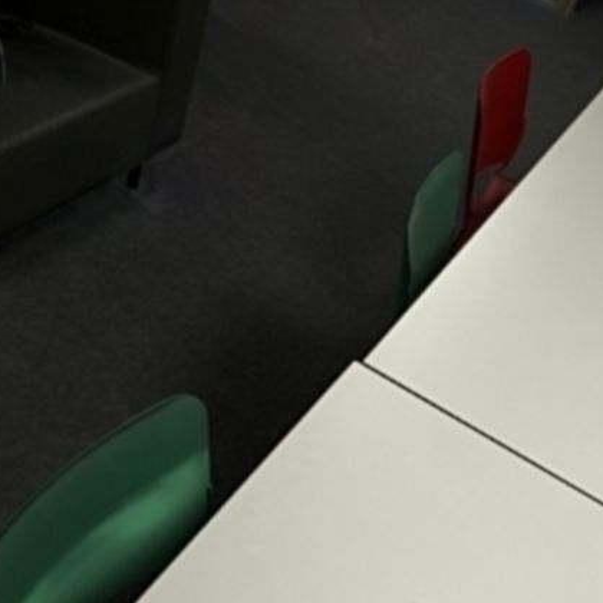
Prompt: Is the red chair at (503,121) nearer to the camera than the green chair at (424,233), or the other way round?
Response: green chair

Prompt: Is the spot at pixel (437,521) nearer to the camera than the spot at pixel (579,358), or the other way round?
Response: spot at pixel (437,521)

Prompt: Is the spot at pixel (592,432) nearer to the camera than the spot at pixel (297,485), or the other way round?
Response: spot at pixel (297,485)

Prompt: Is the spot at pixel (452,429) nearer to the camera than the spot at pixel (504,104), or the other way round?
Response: spot at pixel (452,429)

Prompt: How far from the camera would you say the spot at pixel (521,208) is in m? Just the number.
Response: 1.70

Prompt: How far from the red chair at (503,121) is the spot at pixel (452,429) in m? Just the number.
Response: 1.26

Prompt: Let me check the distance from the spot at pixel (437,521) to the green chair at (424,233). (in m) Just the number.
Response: 0.75

